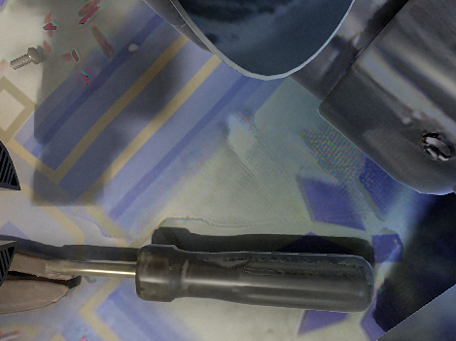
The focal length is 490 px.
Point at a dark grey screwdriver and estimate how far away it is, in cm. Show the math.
Location: (237, 273)
Edge pixels: (45, 266), (374, 285)
Size in pixels = √((374 − 45)² + (285 − 266)²) = 330 px
Physical size ≈ 13.4 cm
Depth = focal length × physical size ÷ size in pixels = 490 × 13.4 ÷ 330 = 19.9 cm
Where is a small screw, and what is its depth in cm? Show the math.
Location: (34, 56)
Edge pixels: (10, 61), (40, 54)
Size in pixels = √((40 − 10)² + (61 − 54)²) = 31 px
Physical size ≈ 1.5 cm
Depth = focal length × physical size ÷ size in pixels = 490 × 1.5 ÷ 31 = 23.7 cm
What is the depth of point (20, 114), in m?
0.234
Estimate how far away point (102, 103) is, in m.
0.228
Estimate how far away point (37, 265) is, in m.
0.217
